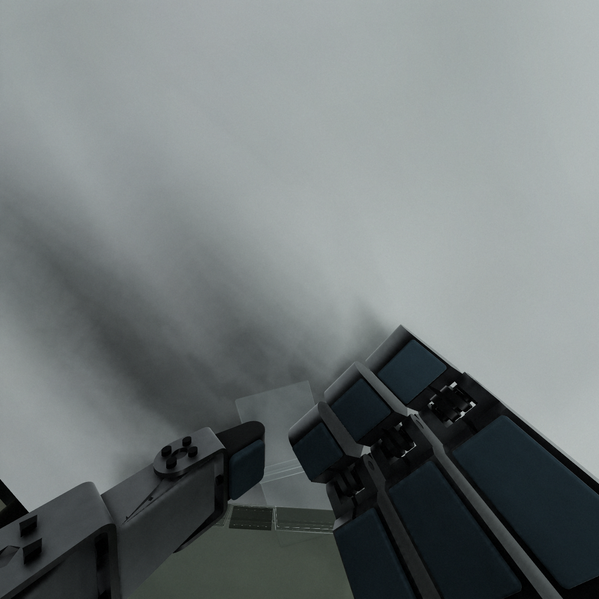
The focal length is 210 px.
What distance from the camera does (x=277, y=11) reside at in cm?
10.1

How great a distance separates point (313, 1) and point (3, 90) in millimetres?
157

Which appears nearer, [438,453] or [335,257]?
[438,453]

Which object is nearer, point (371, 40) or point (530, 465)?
point (530, 465)

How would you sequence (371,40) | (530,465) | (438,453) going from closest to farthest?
1. (530,465)
2. (438,453)
3. (371,40)

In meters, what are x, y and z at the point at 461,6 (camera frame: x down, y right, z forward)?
(-0.148, 0.082, 0.105)

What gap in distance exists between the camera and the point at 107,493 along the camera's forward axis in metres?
0.077

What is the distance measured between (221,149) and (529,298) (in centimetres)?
20.3

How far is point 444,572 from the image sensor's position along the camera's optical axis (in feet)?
0.211

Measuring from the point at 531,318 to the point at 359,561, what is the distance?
162 millimetres

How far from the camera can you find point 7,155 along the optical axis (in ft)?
0.344

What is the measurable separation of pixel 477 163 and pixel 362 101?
2.86 inches

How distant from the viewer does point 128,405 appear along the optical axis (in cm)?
12.8

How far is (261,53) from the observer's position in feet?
0.340

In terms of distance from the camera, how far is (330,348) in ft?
0.421

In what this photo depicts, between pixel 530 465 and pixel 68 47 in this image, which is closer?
pixel 530 465

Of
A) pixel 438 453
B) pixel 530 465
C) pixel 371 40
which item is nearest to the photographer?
pixel 530 465

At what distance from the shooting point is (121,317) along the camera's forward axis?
0.119 m

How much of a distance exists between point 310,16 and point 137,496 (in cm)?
22.3

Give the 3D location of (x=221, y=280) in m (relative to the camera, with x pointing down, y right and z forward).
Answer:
(-0.011, -0.045, 0.119)

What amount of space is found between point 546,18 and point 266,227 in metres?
0.180

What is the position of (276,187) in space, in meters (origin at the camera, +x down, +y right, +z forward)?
(-0.061, -0.012, 0.113)

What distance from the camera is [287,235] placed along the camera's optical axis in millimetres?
117
